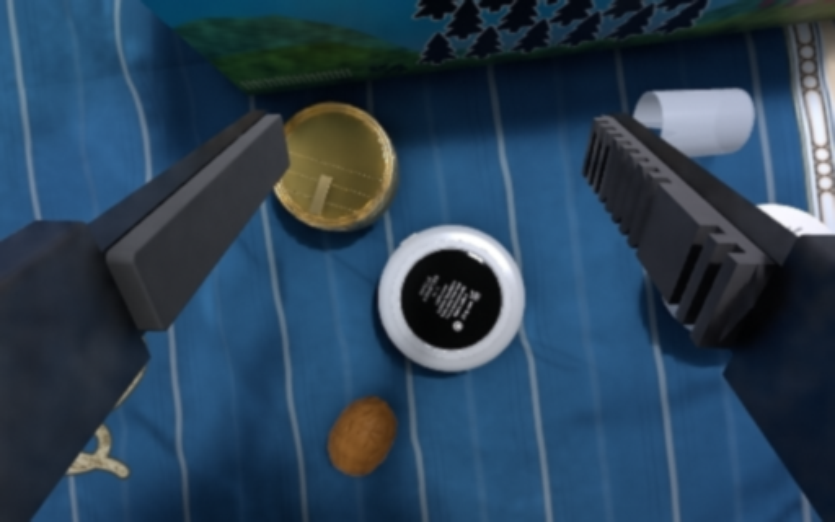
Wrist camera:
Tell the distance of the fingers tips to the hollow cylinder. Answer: Estimated at 18.0 cm.
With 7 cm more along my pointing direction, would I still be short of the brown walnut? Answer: No
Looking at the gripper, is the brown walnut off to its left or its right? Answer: Left, judging by the image.
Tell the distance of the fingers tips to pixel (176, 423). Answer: 25.1 cm away.
